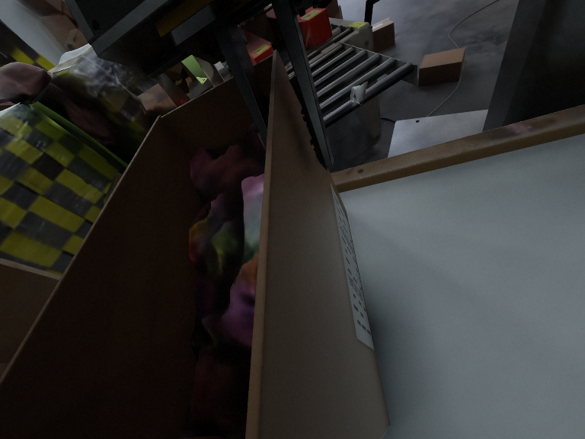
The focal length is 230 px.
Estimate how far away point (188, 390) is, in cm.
13.9
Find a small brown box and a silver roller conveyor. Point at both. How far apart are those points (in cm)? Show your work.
Small brown box: at (448, 73), depth ≈ 124.9 cm
Silver roller conveyor: at (337, 62), depth ≈ 74.0 cm
Gap across the image ≈ 76.7 cm
Depth gap = 124.9 − 74.0 = 50.9 cm
Distance = √(gap across the image² + depth gap²) = √(76.7² + 50.9²) = 92.1 cm
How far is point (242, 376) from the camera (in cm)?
13.2
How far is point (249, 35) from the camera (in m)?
0.978
